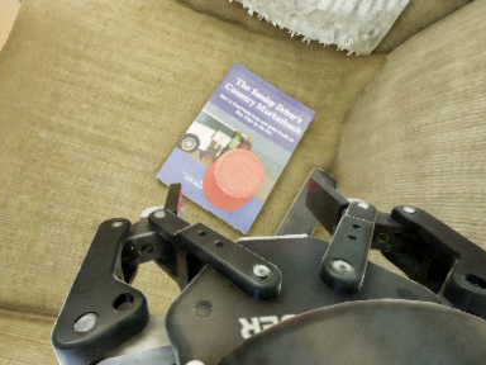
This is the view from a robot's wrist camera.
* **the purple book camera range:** 36.9 cm
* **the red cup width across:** 5.7 cm
